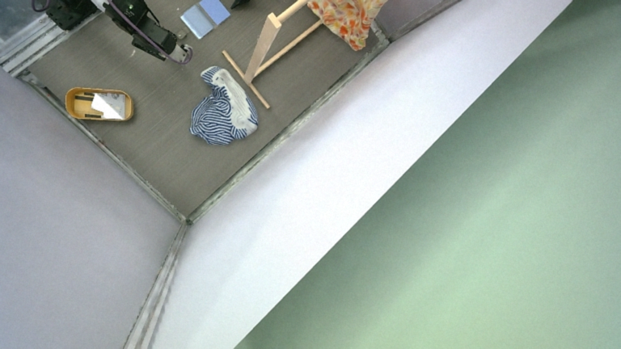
[INFO] Euclidean distance the wooden clothes rack @ (276, 22) to the spot at pixel (20, 178): 58.1 centimetres
[INFO] the grey card holder @ (200, 19) depth estimate: 111.3 centimetres
[INFO] dist the grey card holder @ (200, 19) to the silver credit card @ (116, 107): 43.1 centimetres
[INFO] estimated depth of the wooden clothes rack @ (276, 22): 58.5 centimetres
